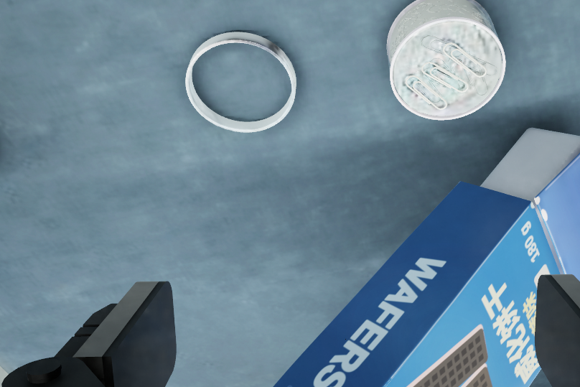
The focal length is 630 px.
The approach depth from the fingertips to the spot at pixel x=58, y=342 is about 33.5cm.
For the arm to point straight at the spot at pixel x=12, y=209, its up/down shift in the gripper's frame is 4.9cm down.
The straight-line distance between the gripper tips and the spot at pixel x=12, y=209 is 35.0cm.
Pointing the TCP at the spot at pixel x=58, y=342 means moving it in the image down.
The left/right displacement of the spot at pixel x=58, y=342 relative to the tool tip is 23.7cm to the left.
